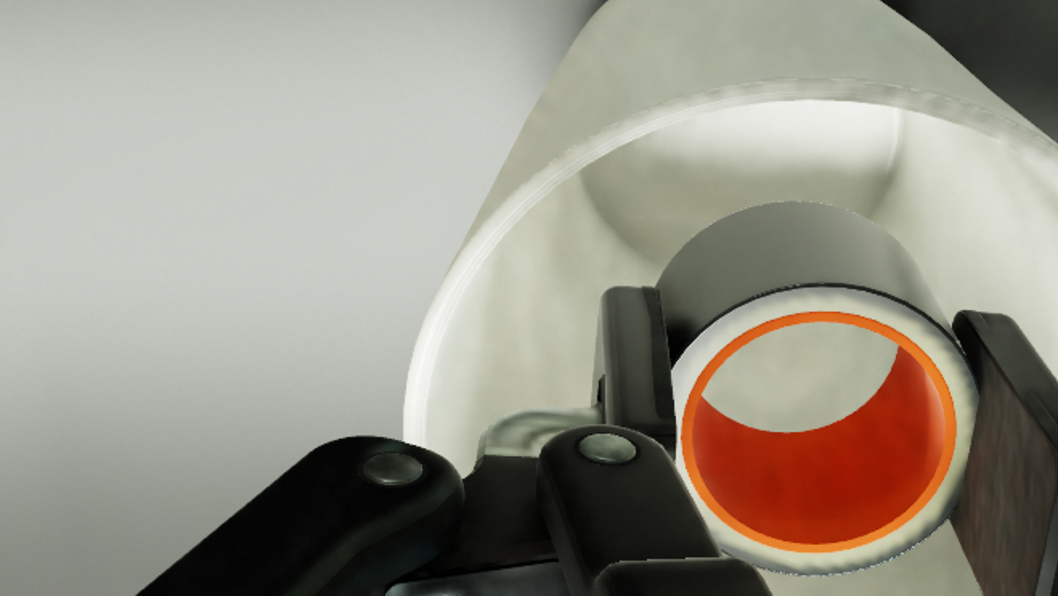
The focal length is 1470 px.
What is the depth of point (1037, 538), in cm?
13.7
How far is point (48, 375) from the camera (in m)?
0.30
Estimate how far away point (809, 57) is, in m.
0.16
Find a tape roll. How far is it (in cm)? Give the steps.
Location: (805, 508)
Opposite edges: (802, 200), (845, 573)
Apparent size = sqrt((845 - 802)**2 + (573 - 200)**2) = 375 px
True size ~ 4.2 cm
Depth = focal length * true size / apparent size = 1470 * 4.2 / 375 = 16.5 cm
